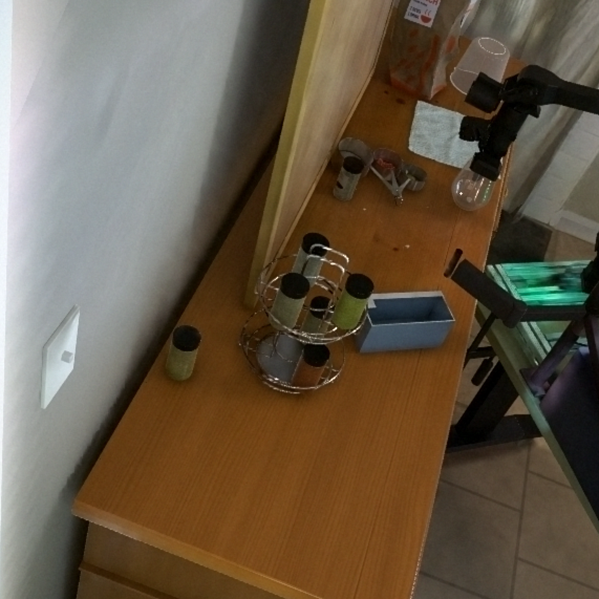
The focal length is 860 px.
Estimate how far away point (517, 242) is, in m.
3.373
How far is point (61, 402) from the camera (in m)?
1.008
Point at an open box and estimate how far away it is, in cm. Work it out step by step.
Location: (389, 312)
Edges: (401, 292), (404, 349)
Apparent span = sqrt((404 - 401)^2 + (349 - 292)^2) = 57 px
Physical span ≈ 10.3 cm
Depth = focal length * physical span / apparent span = 860 * 10.3 / 57 = 155.4 cm
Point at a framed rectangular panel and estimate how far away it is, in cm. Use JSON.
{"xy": [342, 51], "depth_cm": 147.0}
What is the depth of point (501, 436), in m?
2.493
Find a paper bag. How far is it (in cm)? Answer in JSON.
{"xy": [426, 27], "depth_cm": 204.3}
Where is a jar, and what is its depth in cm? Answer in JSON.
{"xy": [185, 346], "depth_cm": 131.4}
